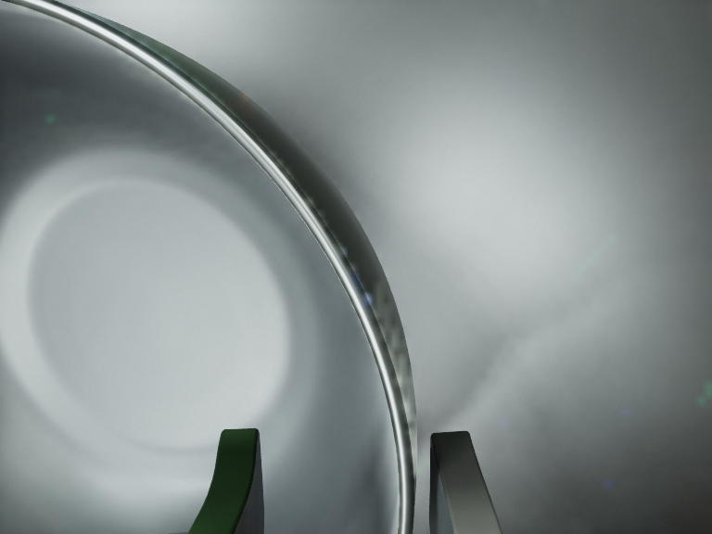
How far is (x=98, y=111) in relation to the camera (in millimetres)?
169

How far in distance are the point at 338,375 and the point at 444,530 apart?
6.8cm

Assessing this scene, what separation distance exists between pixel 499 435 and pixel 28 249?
0.140 m

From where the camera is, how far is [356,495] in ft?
0.546

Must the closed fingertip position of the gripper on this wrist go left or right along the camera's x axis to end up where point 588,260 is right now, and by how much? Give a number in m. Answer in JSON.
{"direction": "right", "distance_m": 0.056}

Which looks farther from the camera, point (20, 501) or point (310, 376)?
point (20, 501)

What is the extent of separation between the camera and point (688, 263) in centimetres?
15.6

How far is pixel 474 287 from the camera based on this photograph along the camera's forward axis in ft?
0.562

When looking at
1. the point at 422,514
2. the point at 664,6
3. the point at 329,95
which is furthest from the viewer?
the point at 422,514

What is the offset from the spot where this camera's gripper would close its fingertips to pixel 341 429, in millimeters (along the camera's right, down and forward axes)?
(-2, 1, 43)

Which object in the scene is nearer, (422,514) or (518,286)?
(518,286)

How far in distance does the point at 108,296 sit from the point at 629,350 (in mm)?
139

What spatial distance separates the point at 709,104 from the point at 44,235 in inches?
6.72

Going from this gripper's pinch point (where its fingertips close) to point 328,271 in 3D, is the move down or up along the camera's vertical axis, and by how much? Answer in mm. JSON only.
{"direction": "up", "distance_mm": 39}

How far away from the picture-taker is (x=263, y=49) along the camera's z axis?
0.549 feet

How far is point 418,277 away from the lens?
0.571ft

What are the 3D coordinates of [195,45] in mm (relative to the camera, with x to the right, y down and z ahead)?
(-40, -55, 172)

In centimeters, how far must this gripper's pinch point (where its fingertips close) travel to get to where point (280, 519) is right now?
6.3

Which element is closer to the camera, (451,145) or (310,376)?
(451,145)

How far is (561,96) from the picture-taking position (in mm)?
153

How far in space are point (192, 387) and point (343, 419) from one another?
48mm

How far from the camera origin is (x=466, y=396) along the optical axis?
0.180 meters

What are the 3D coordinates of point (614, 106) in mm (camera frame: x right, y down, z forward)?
(56, -35, 151)

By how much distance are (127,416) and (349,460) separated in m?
0.074

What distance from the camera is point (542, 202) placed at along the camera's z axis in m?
0.161

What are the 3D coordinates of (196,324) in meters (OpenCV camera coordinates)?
(-0.044, 0.016, 0.190)

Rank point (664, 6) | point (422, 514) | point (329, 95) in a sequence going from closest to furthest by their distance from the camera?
1. point (664, 6)
2. point (329, 95)
3. point (422, 514)
